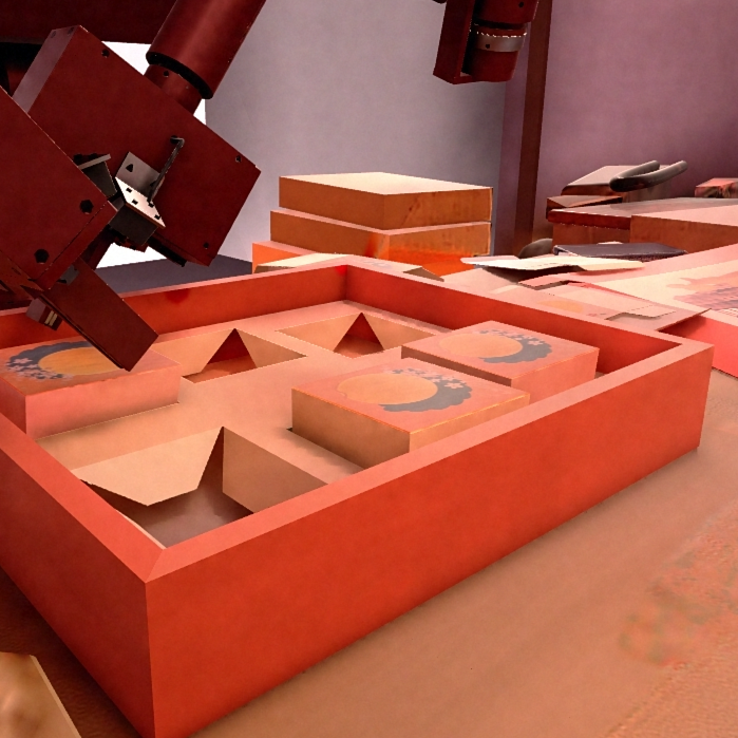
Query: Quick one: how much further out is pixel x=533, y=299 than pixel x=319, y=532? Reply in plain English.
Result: The distance from the camera to pixel x=533, y=299 exceeds that to pixel x=319, y=532 by 1.7 ft.
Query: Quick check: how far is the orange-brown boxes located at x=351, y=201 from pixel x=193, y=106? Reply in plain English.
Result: The direct distance between the orange-brown boxes located at x=351, y=201 and pixel x=193, y=106 works out to 4.2 ft.
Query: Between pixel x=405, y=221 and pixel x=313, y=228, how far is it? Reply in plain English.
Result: In the real scene, pixel x=313, y=228 and pixel x=405, y=221 are separated by 0.7 ft, point to point.
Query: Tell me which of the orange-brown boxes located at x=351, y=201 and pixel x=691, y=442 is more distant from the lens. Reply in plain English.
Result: Of the pair the orange-brown boxes located at x=351, y=201 and pixel x=691, y=442, the one farther out is the orange-brown boxes located at x=351, y=201.
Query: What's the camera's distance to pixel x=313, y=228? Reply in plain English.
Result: Looking through the camera, pixel x=313, y=228 is about 6.0 ft away.
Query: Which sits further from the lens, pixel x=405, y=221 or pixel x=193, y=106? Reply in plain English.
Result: Comparing how far pixel x=193, y=106 and pixel x=405, y=221 are from the camera, the farther is pixel x=405, y=221.
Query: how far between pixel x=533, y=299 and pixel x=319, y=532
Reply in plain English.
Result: A string stretched from pixel x=533, y=299 to pixel x=319, y=532 would measure 1.8 ft.
